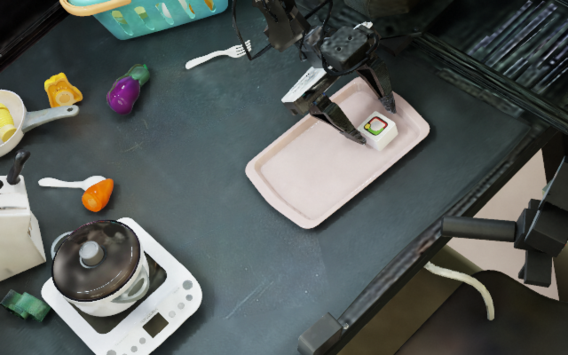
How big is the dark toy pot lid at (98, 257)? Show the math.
Physical size ≈ 11.6 cm
Endpoints: (62, 294), (129, 227)
Size in the image = √((129 − 62)² + (294 − 227)²) = 95 px
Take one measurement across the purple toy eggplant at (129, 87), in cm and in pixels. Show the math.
Physical size ≈ 3.7 cm
Endpoints: (116, 80), (139, 93)
Size in the image = √((139 − 116)² + (93 − 80)²) = 26 px
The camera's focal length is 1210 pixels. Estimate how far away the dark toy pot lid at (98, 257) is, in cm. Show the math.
Depth = focal length × physical size ÷ size in the image = 1210 × 11.6 ÷ 95 = 147.7 cm
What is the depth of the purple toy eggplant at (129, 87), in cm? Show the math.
Depth = focal length × physical size ÷ size in the image = 1210 × 3.7 ÷ 26 = 172.2 cm
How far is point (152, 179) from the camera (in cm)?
166.6
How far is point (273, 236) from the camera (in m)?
1.558
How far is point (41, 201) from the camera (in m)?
1.694
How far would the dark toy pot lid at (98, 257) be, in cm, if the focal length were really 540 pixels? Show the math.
Depth = focal length × physical size ÷ size in the image = 540 × 11.6 ÷ 95 = 65.9 cm
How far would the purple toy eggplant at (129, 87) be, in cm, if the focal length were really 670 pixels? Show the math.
Depth = focal length × physical size ÷ size in the image = 670 × 3.7 ÷ 26 = 95.3 cm
